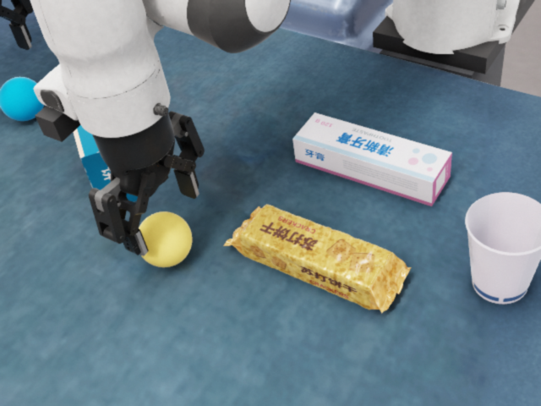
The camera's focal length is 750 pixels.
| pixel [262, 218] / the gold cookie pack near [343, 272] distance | 12 cm. |
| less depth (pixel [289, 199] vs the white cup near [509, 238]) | The white cup near [509, 238]. |
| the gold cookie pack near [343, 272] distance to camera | 77 cm. |
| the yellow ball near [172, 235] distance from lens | 81 cm. |
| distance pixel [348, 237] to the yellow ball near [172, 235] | 19 cm. |
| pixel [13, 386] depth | 76 cm. |
